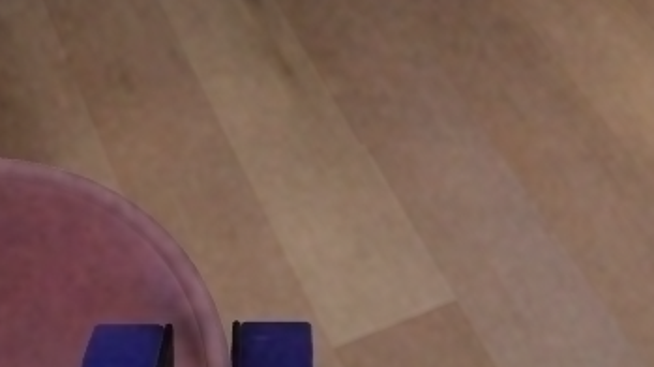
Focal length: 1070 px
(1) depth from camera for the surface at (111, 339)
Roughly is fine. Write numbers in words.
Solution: Fifteen centimetres
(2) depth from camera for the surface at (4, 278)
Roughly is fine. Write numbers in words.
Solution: Eighteen centimetres
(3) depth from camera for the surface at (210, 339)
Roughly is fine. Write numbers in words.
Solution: Fourteen centimetres
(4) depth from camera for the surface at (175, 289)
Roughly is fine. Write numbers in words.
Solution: Fifteen centimetres
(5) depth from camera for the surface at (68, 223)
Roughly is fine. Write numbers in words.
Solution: Seventeen centimetres
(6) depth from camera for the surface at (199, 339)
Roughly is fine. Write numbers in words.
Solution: Fifteen centimetres
